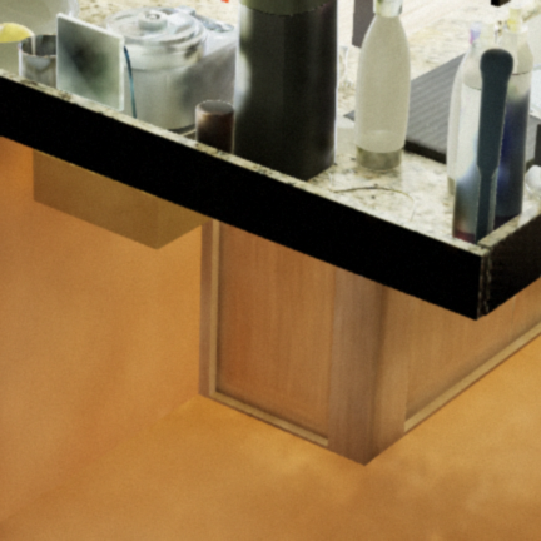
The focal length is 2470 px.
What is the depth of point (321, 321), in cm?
451.6
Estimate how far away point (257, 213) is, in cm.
362.1
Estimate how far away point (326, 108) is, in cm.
378.1
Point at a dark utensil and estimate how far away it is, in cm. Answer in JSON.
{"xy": [494, 80], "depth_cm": 336.0}
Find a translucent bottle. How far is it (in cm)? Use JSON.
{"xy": [386, 153], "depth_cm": 382.8}
